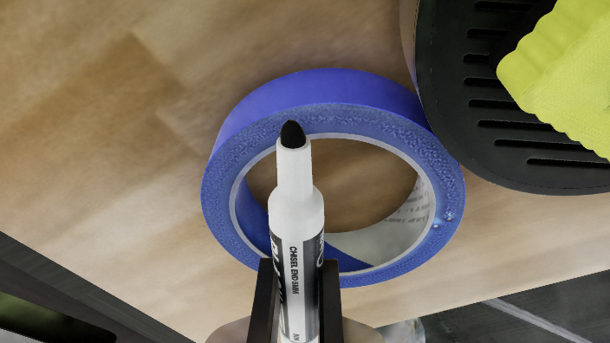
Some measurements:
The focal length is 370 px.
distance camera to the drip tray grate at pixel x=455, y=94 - 10.4 cm
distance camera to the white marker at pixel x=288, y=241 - 10.9 cm
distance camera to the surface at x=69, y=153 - 16.6 cm
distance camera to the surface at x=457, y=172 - 13.1 cm
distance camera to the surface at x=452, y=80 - 10.2 cm
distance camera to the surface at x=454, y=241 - 19.4 cm
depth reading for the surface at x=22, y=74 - 14.2 cm
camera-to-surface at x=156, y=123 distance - 15.4 cm
